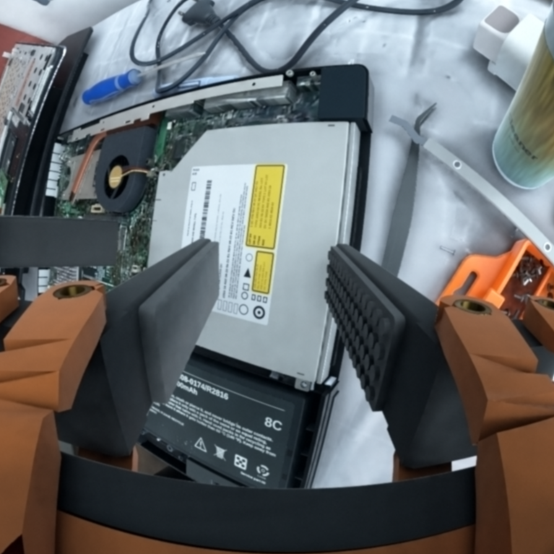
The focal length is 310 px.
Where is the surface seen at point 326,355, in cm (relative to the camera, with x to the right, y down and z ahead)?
(2.4, 3.8, 14.9)

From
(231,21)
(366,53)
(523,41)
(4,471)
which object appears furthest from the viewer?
(231,21)

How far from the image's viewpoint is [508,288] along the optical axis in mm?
124

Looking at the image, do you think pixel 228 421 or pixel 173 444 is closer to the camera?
pixel 228 421

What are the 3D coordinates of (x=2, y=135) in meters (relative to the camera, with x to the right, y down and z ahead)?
(-0.368, -0.189, 0.275)

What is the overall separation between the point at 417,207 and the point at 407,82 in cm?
7.3

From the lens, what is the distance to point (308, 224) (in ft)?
0.492

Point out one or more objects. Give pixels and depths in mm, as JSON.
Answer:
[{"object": "black power cord", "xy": [203, 11], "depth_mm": 186}, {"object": "dark grey tweezers", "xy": [399, 220], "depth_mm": 146}, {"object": "long metal strip", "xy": [546, 244], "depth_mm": 103}, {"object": "black cooling fan", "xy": [129, 167], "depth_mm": 206}, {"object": "blue screwdriver", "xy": [134, 76], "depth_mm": 216}]

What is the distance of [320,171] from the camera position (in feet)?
0.479

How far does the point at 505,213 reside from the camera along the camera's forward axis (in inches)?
4.41

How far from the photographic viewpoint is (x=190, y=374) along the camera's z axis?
0.604ft

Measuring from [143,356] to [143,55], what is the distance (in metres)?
0.314

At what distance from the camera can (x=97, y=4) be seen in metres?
0.291

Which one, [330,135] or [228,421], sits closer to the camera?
[330,135]

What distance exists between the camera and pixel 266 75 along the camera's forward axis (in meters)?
0.155

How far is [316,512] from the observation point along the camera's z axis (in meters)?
0.016

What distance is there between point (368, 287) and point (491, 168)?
0.405 ft

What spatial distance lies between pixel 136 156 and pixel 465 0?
255 millimetres
